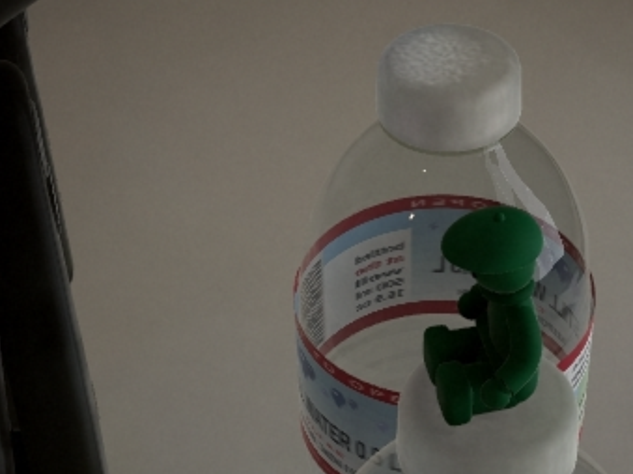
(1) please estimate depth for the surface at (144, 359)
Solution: 56.4 cm
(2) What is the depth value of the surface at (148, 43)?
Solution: 69.8 cm
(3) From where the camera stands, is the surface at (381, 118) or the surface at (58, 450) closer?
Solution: The surface at (58, 450)
